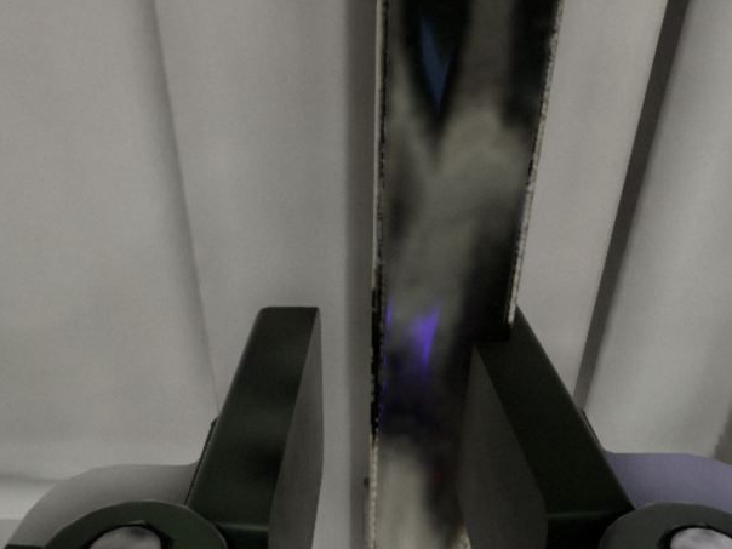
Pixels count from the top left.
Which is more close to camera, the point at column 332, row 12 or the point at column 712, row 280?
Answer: the point at column 332, row 12
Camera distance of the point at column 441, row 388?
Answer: approximately 78 mm
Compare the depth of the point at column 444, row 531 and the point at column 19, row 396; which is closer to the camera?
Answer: the point at column 444, row 531
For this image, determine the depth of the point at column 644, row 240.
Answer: approximately 105 mm
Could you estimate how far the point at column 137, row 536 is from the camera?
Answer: approximately 45 mm
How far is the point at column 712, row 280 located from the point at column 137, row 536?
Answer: approximately 90 mm
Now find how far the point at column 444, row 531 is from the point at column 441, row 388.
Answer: approximately 25 mm
